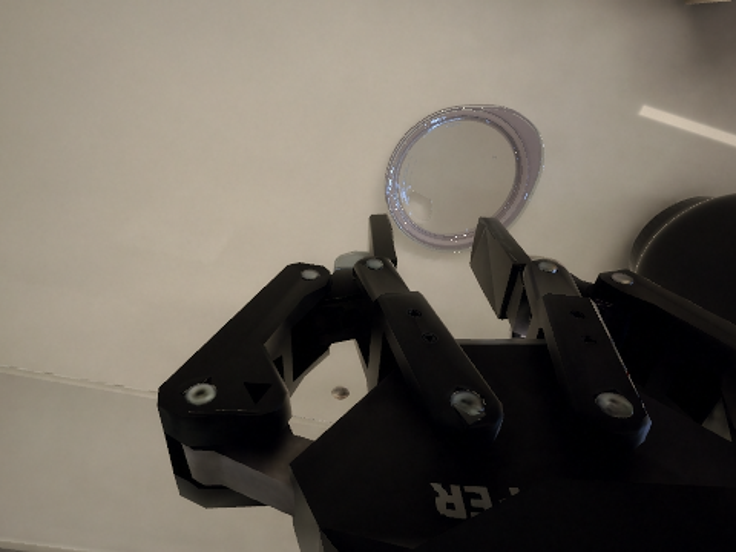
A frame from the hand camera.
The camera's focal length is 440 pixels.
what depth is the clear tumbler lid at (456, 146) at
Answer in a sentence. The clear tumbler lid at (456, 146) appears at a camera distance of 23.1 cm.
Taking 20 cm as the threshold, is point (118, 335) beyond it from the camera? yes
distance from camera to point (393, 494)? Tell me briefly. The camera depth at point (393, 494) is 7.0 cm.
Determine whether point (37, 23) or point (331, 499) is closer to the camera. Answer in a sentence. When point (37, 23) and point (331, 499) are compared by distance to the camera, the closer is point (331, 499).
need distance point (588, 417) to the clear tumbler lid at (456, 146)
Answer in a sentence. Measured point to point, point (588, 417) and the clear tumbler lid at (456, 146) are 17.9 cm apart.
